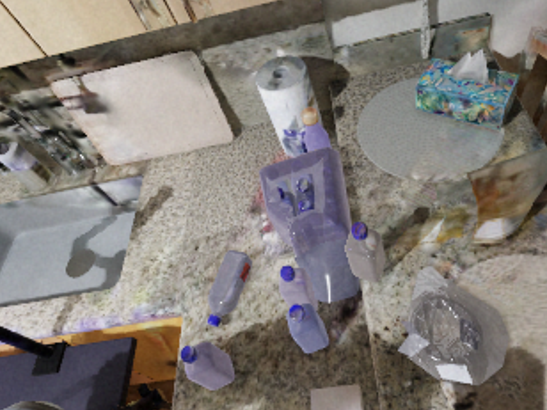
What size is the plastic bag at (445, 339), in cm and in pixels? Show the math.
Actual size ≈ 16.7 cm
Endpoints: (425, 370), (475, 296)
Size in pixels = √((475 - 425)² + (370 - 296)²) = 89 px
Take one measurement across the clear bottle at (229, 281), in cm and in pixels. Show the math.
Actual size ≈ 15.9 cm
Endpoints: (216, 315), (241, 252)
Size in pixels = √((241 - 216)² + (315 - 252)²) = 68 px
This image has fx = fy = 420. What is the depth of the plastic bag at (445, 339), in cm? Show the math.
Depth = focal length · actual size / size in pixels = 420 · 16.7 / 89 = 78.8 cm
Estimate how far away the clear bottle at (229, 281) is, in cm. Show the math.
Depth = focal length · actual size / size in pixels = 420 · 15.9 / 68 = 98.2 cm
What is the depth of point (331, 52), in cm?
123.9
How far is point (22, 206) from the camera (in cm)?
152.3
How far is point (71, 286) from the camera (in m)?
1.450
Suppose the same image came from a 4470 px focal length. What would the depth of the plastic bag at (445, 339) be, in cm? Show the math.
Depth = focal length · actual size / size in pixels = 4470 · 16.7 / 89 = 838.8 cm
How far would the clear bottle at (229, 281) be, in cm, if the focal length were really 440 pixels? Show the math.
Depth = focal length · actual size / size in pixels = 440 · 15.9 / 68 = 102.9 cm
